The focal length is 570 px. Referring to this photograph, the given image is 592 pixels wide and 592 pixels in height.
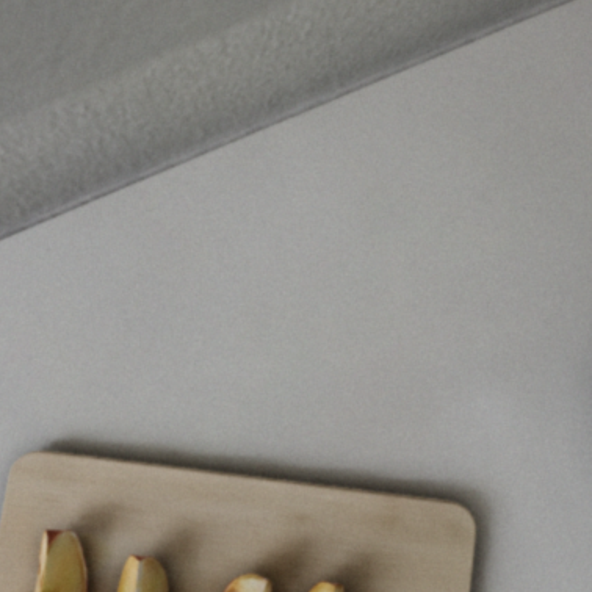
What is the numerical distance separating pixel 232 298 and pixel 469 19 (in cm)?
18.7

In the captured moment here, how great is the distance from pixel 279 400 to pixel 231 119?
14.2 centimetres

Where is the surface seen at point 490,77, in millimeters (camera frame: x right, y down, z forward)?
(105, -112, 313)

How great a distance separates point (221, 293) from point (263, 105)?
3.79 inches

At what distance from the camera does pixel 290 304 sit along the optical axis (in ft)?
0.95

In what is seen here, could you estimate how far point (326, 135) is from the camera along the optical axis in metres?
0.31

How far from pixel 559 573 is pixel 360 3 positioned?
0.28m

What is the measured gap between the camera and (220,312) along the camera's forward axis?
0.29 m

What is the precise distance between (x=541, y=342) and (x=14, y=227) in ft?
0.90

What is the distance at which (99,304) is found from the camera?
295 millimetres

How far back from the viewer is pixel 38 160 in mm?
273

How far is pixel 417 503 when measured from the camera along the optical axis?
25.2cm

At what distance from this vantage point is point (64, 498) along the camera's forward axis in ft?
0.86

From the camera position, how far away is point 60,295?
0.30 meters

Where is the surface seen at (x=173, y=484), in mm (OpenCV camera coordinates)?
(-57, 90, 261)

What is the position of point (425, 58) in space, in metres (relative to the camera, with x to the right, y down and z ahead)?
(0.072, -0.125, 0.325)

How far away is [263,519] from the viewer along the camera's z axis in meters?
0.25
